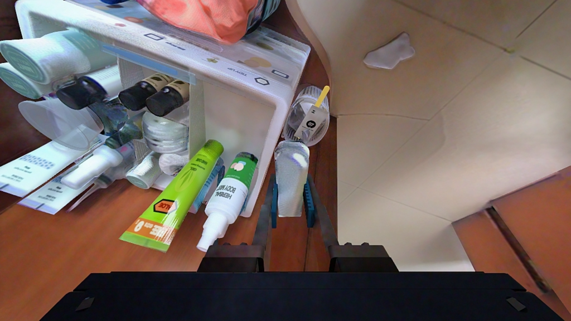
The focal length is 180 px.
Q: I want to know how far the black capped white bottle seen at (107, 85) is from the camera.
A. 18.5cm B. 29.2cm
A: A
Q: Please determine how far apart the black capped white bottle seen at (107, 85) and the spot at (233, 134) are.
A. 6.3cm B. 13.8cm
A: B
Q: Which has more distance from the camera: the spot at (257, 174) or the spot at (211, 68)?
A. the spot at (211, 68) B. the spot at (257, 174)
A: B
Q: What's the depth of the spot at (506, 278) in this frame?
A. 1.4cm B. 0.6cm C. 6.4cm D. 3.0cm
A: C
Q: Say the depth of the spot at (233, 134).
A. 14.3cm B. 8.1cm C. 25.2cm D. 4.6cm
A: C
Q: distance between the spot at (169, 122) and the spot at (177, 212)?
A. 16.0cm B. 10.5cm
A: B
Q: Estimate the distance between the camera and the spot at (169, 122).
A. 35.7cm B. 21.0cm C. 7.2cm D. 12.3cm
A: B
Q: Kindly provide the distance between the spot at (211, 68) and the spot at (318, 219).
A. 8.3cm B. 17.6cm
A: B
